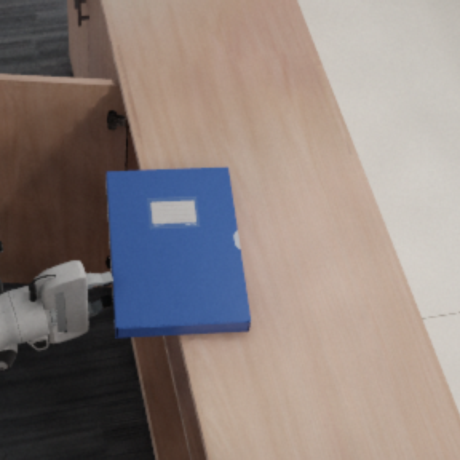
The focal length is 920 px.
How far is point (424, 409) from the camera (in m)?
1.483
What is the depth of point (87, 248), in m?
2.378
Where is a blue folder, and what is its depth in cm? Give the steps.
Position in the image: (198, 286)
Edge pixels: (110, 255), (241, 248)
Span in pixels = sqrt((241 - 110)**2 + (255 - 248)**2) = 131 px
Physical span ~ 22.5 cm
Depth = focal length * physical span / span in pixels = 920 * 22.5 / 131 = 158.0 cm
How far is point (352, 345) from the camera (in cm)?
153.8
